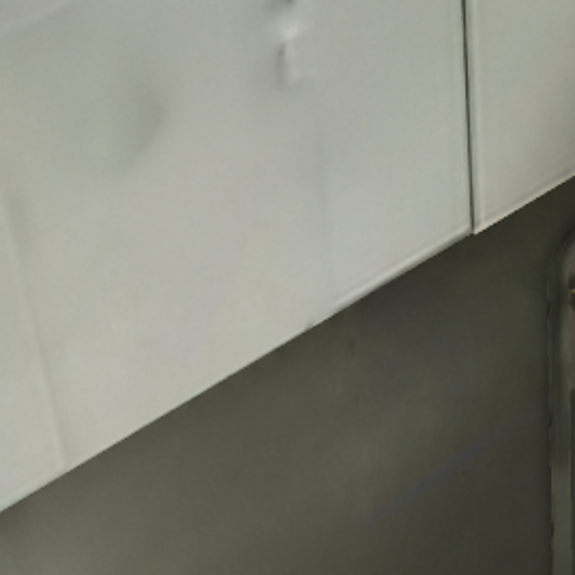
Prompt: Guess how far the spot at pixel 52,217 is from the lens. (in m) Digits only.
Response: 1.10

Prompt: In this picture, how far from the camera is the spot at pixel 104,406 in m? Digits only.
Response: 1.20

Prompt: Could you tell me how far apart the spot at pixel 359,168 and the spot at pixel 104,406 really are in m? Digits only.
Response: 0.20

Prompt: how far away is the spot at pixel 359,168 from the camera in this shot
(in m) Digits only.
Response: 1.23

